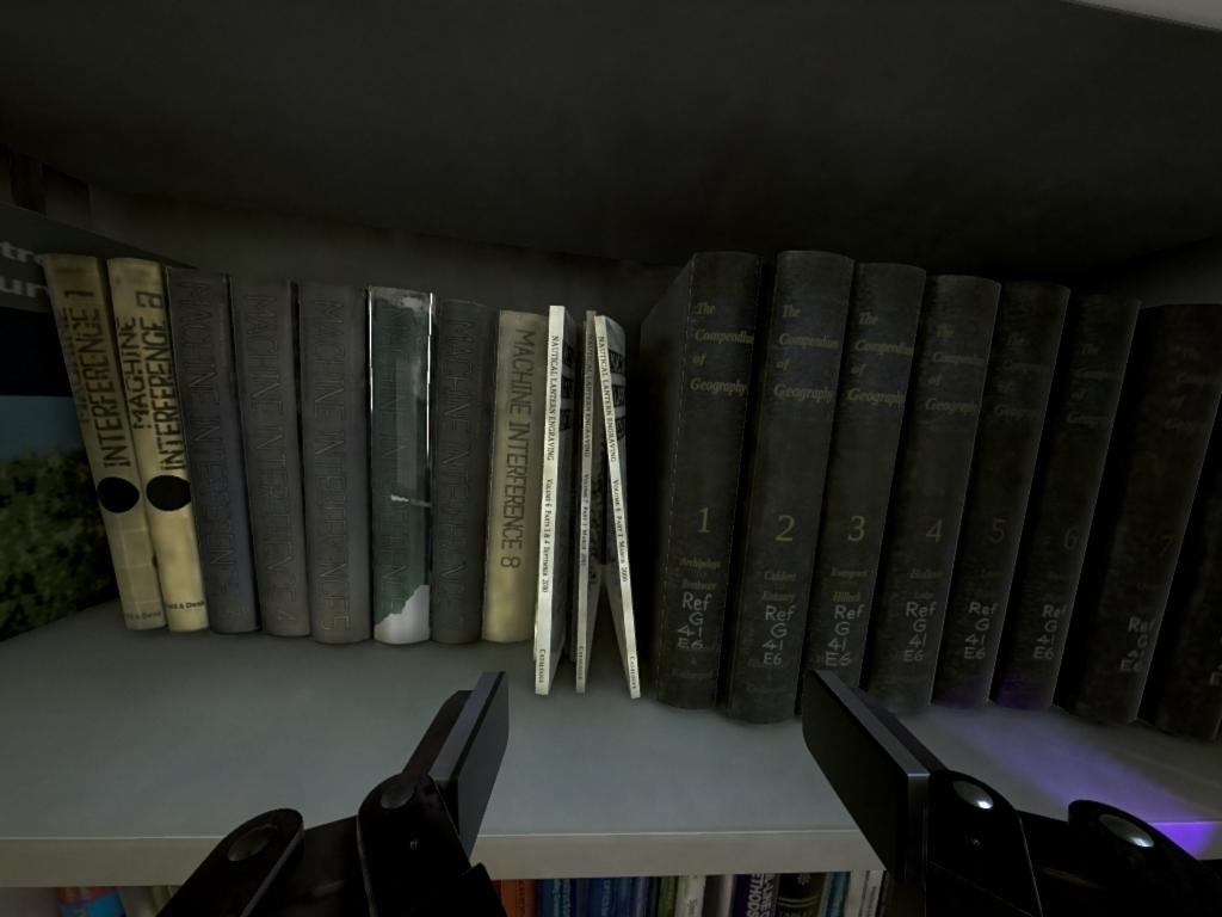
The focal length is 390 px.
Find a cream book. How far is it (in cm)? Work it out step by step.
Pixel: (135, 566)
Opposite edges: (72, 254), (156, 629)
Size in pixels = sqrt((156 - 72)^2 + (629 - 254)^2) = 384 px
Real size: about 25.1 cm
Distance = focal length * real size / size in pixels = 390 * 25.1 / 384 = 25.5 cm
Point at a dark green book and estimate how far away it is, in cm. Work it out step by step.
Pixel: (390, 324)
Opposite edges: (404, 288), (404, 645)
Size in pixels = 645 - 288 = 357 px
Real size: about 25.5 cm
Distance = focal length * real size / size in pixels = 390 * 25.5 / 357 = 27.9 cm
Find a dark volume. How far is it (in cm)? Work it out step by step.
Pixel: (1117, 577)
Opposite edges: (1098, 721), (1190, 303)
Size in pixels = sqrt((1190 - 1098)^2 + (721 - 303)^2) = 428 px
Real size: about 28.1 cm
Distance = focal length * real size / size in pixels = 390 * 28.1 / 428 = 25.6 cm
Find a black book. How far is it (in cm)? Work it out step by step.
Pixel: (686, 539)
Opposite edges: (658, 702), (706, 252)
Size in pixels = sqrt((706 - 658)^2 + (702 - 252)^2) = 453 px
Real size: about 28.1 cm
Distance = focal length * real size / size in pixels = 390 * 28.1 / 453 = 24.2 cm
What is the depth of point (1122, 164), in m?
0.22
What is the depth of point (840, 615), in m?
0.24
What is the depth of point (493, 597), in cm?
30.0
